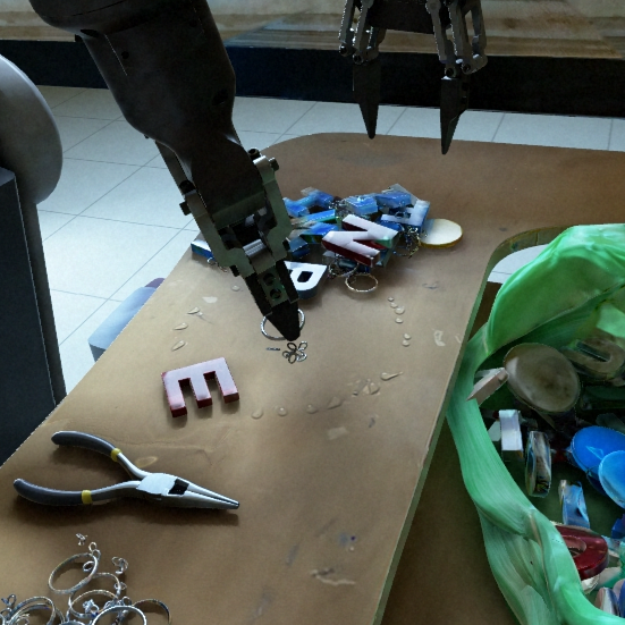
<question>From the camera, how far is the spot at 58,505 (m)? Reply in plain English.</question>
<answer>The z-distance from the camera to the spot at 58,505 is 0.388 m.</answer>
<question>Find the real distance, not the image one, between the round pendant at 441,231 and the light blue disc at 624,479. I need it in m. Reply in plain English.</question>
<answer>The estimated distance from the light blue disc at 624,479 to the round pendant at 441,231 is 0.252 m.</answer>
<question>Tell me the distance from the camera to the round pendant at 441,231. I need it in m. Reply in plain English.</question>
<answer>Along the camera's viewing axis, the round pendant at 441,231 is 0.595 m out.</answer>
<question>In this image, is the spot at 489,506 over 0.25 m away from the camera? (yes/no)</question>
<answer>yes</answer>
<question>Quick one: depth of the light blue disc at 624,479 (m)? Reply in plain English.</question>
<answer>The range from the camera to the light blue disc at 624,479 is 0.421 m.</answer>
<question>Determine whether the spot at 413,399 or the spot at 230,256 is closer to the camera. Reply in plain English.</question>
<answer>In the comparison between the spot at 413,399 and the spot at 230,256, the closer to the camera is the spot at 230,256.</answer>
